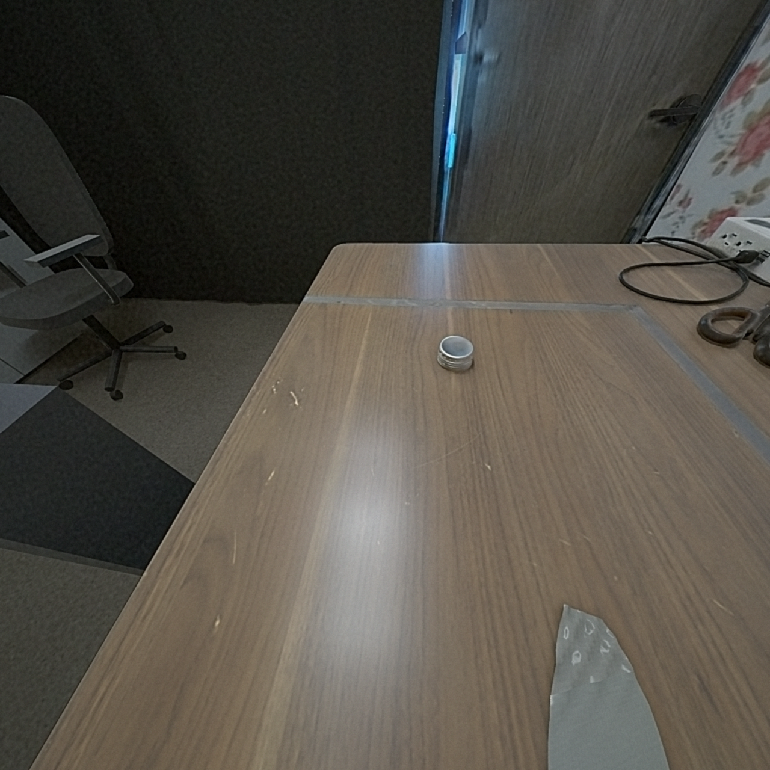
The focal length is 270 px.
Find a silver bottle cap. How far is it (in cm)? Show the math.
Location: (459, 348)
Edges: (437, 350), (472, 357)
Size in the image = sqrt((472 - 437)**2 + (357 - 350)**2) = 36 px
Actual size ~ 3.7 cm
Distance from the camera = focal length * actual size / size in the image = 270 * 3.7 / 36 = 27.8 cm
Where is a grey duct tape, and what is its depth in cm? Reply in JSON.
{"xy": [611, 703], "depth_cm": 13.6}
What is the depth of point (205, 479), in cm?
22.5
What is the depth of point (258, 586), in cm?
17.5
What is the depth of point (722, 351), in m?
0.300
